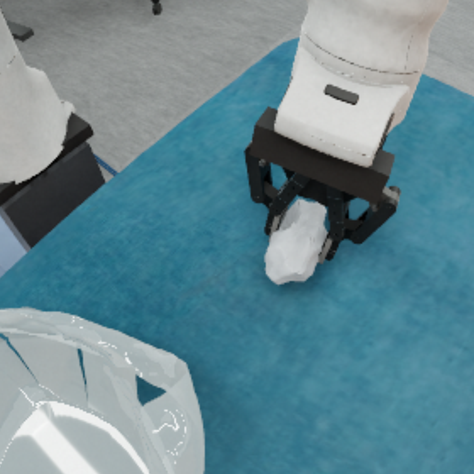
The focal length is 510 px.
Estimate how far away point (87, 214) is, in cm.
56.6
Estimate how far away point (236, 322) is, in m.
0.467
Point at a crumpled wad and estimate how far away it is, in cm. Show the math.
Position in the image: (297, 251)
Endpoints: (272, 234), (321, 252)
Size in the image = √((321 − 272)² + (252 − 234)²) = 52 px
Actual size ≈ 4.7 cm
Distance from the camera = focal length × actual size ÷ size in the image = 510 × 4.7 ÷ 52 = 46.1 cm
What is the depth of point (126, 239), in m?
0.538
